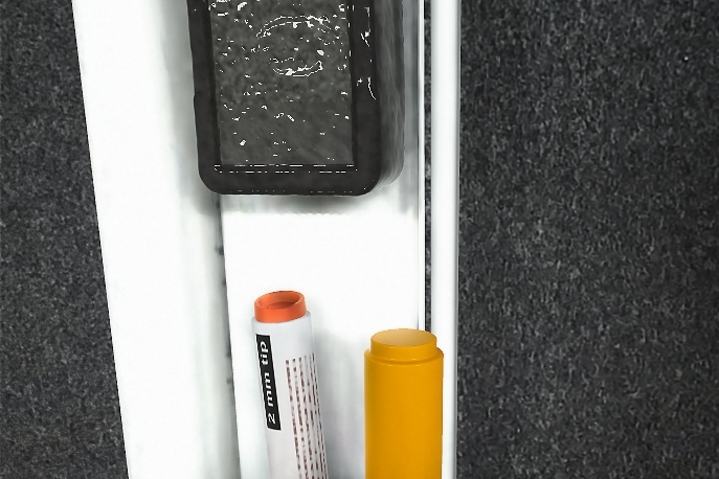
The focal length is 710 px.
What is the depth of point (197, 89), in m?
0.18
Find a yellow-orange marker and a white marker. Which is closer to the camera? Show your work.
Yellow-orange marker: at (399, 381), depth: about 16.7 cm
White marker: at (294, 341), depth: about 20.8 cm
Comparison: 16.7 < 20.8
Closer: yellow-orange marker
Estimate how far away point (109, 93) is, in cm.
19.1
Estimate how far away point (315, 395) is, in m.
0.22
